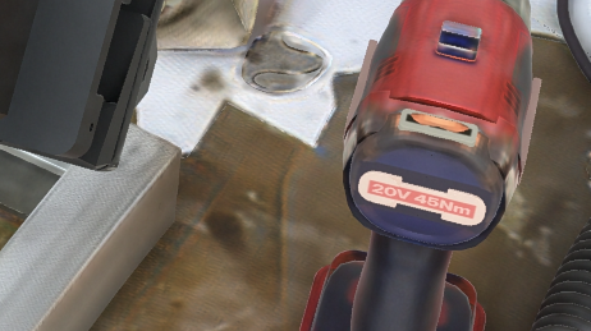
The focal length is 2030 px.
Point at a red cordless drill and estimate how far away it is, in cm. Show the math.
Position in the image: (471, 104)
Edges: (358, 76), (534, 116)
Size in pixels = √((534 − 358)² + (116 − 76)²) = 180 px
Physical size ≈ 6.3 cm
Distance = focal length × physical size ÷ size in pixels = 2030 × 6.3 ÷ 180 = 71.0 cm
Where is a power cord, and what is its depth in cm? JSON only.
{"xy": [582, 55], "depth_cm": 102.8}
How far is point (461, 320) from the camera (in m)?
0.83
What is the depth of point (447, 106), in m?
0.69
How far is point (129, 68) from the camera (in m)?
0.57
